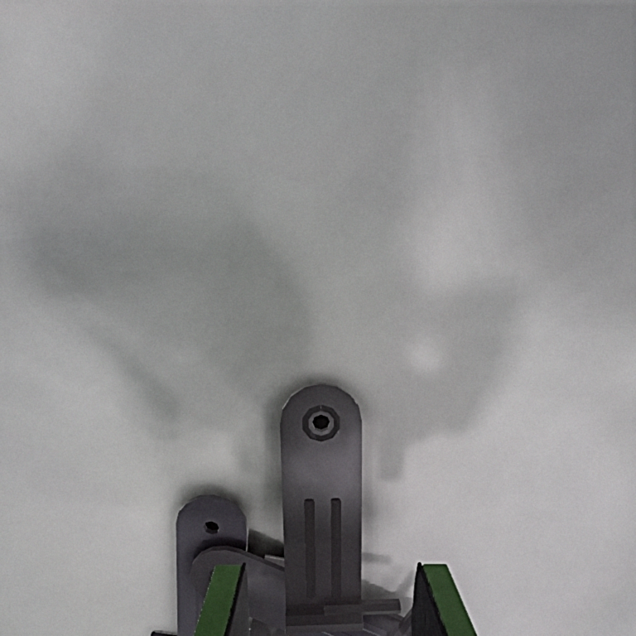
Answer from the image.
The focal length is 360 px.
What's the lateral misalignment of point (11, 178) relative to the jaws? I need it in cm. Number only. Positive means right. -11
What's the lateral misalignment of point (220, 446) relative to the jaws? I need it in cm. Number only. Count right as positive. -4
What's the lateral misalignment of point (447, 332) relative to the jaws? I need it in cm. Number only. Use signs: + is right. 4
Determine if the end effector, advanced 4.8 centimetres along its pointing direction, would still be short of point (447, 332). no
